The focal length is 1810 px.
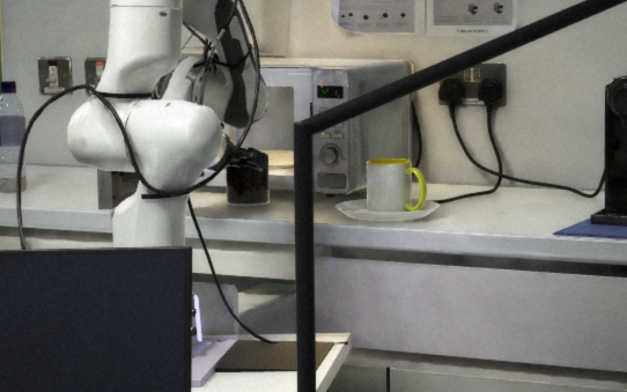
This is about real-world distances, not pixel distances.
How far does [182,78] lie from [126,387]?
90.8 centimetres

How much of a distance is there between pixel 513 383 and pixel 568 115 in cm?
70.8

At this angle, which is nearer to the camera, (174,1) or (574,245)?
(174,1)

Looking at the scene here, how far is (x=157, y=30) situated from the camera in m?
2.721

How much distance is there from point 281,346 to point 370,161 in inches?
21.79

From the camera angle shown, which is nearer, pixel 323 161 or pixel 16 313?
pixel 16 313

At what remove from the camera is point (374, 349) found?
3200 mm

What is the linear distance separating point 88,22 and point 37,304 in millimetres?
1725

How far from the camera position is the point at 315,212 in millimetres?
3327

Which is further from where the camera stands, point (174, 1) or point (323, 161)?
point (323, 161)

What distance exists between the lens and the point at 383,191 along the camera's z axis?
3.216 m

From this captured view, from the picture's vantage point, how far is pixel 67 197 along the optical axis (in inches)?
140.86

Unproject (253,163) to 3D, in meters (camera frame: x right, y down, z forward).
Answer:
(-0.109, -0.059, 3.308)

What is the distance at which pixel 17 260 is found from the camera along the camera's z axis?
2.390 meters

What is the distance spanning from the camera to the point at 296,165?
241.6 centimetres

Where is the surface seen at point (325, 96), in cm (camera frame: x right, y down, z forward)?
(2.3, -18.9, 344.4)

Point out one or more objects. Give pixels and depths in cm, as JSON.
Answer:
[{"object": "mug", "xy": [386, 191], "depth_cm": 321.5}, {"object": "blue mat", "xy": [602, 233], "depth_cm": 300.5}]

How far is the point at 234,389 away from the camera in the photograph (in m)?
2.572
